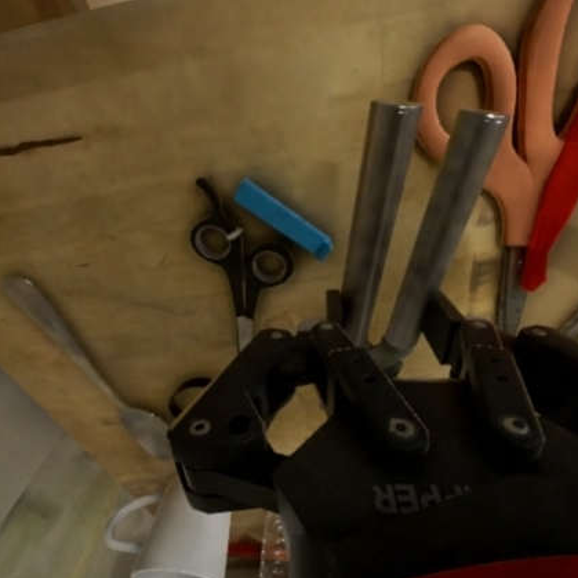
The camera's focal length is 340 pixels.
**How far from the camera would you say the metal can opener at [415, 297] is?**
5.7 in

**How far is the small blue bag clip at [293, 221] from where the picture was taken?**
7.5 in

**Need the closer of the black scissors at [242, 300] and the point at [46, 500] to the camera.**
the black scissors at [242, 300]

